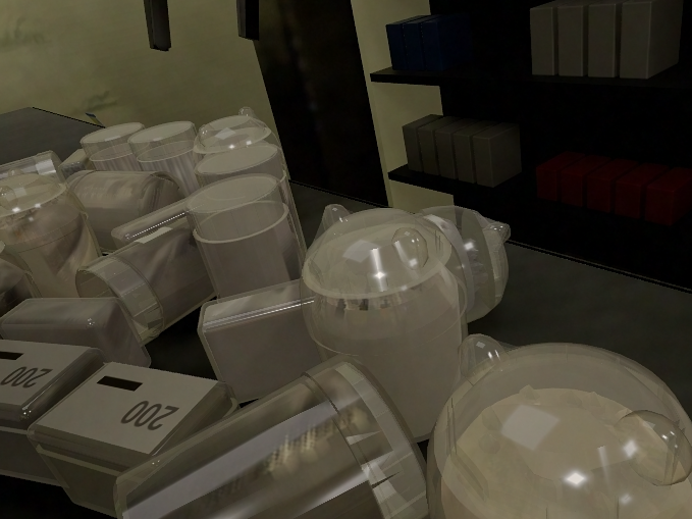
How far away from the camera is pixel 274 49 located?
100.8cm

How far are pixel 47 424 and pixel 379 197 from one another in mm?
946

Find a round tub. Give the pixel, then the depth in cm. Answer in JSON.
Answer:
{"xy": [193, 511], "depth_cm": 16.6}

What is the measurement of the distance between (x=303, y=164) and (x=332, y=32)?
240 millimetres

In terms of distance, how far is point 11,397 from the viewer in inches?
10.60

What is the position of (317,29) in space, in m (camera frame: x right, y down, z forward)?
(-0.045, -0.383, 0.979)

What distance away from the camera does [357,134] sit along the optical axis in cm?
108.1

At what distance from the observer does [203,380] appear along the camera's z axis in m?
0.251

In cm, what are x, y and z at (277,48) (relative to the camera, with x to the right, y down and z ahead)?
(-11.3, -35.6, 99.9)

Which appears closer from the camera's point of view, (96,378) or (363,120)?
(96,378)

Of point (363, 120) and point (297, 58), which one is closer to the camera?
point (297, 58)

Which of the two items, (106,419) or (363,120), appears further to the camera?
(363,120)

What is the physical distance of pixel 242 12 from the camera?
1.396 ft

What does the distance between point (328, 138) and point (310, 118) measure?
0.049 meters

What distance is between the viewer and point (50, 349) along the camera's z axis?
0.301m

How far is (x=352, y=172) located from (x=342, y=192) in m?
0.041

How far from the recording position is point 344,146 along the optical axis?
1.072 meters

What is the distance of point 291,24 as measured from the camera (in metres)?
0.953
